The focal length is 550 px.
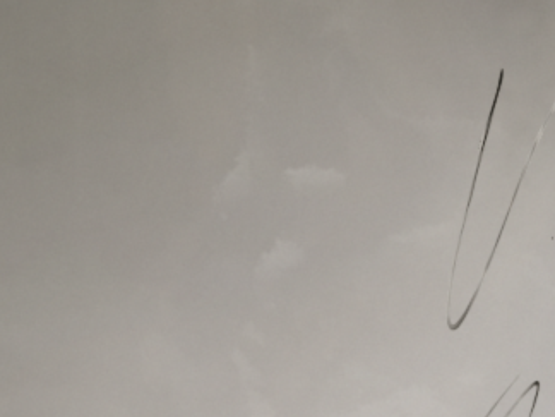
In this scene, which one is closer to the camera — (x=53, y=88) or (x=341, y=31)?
(x=53, y=88)

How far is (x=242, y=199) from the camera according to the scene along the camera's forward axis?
0.562ft

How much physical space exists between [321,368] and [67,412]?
0.091 metres

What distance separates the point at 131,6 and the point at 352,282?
120 millimetres

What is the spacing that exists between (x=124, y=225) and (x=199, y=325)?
0.131 ft

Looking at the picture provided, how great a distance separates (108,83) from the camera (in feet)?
0.480

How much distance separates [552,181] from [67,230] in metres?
0.226

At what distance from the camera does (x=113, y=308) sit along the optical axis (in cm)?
15.5

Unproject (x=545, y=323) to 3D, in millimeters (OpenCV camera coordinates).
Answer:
(144, 63, 267)

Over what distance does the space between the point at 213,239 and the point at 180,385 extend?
1.90 inches

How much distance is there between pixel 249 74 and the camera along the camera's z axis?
0.548 feet

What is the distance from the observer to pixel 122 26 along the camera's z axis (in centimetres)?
14.6

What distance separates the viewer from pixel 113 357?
0.512ft

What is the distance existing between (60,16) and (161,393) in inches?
4.58

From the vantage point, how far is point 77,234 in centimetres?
14.7

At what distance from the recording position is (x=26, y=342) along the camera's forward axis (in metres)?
0.143

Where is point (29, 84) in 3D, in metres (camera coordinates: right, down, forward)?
(-0.067, -0.033, 0.136)

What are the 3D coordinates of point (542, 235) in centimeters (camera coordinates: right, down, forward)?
(13.3, 1.4, 25.4)

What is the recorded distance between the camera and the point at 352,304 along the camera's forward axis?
0.198 metres

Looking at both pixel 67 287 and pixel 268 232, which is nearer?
pixel 67 287
